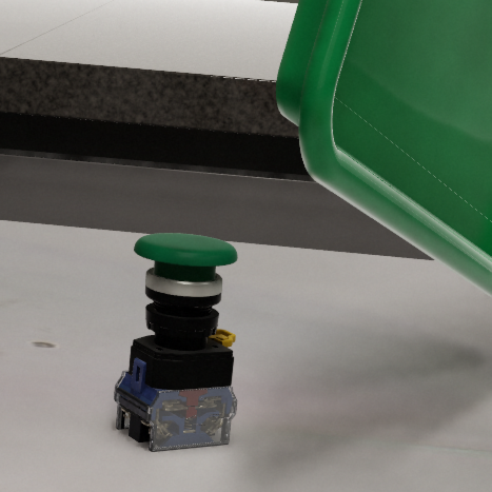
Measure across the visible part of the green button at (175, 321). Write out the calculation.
Real span ≈ 7.8 cm
Edge pixels: (175, 449), (176, 233)
Apparent span = √((176 - 175)² + (449 - 233)²) = 216 px
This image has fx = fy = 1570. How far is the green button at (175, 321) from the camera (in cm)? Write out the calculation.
Depth = focal length · real span / apparent span = 1570 · 7.8 / 216 = 56.7 cm
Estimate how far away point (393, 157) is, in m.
0.571
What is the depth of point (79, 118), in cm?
103.3
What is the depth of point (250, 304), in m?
0.808
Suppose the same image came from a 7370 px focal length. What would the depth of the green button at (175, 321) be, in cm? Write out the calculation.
Depth = focal length · real span / apparent span = 7370 · 7.8 / 216 = 266.1 cm
